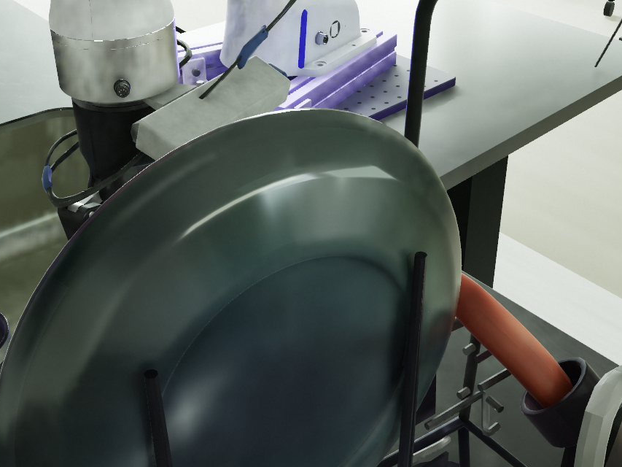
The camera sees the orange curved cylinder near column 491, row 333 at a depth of forty-five centimetres.
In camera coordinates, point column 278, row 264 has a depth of thirty-three centimetres.
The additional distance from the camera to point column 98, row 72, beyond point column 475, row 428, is twelve centimetres.
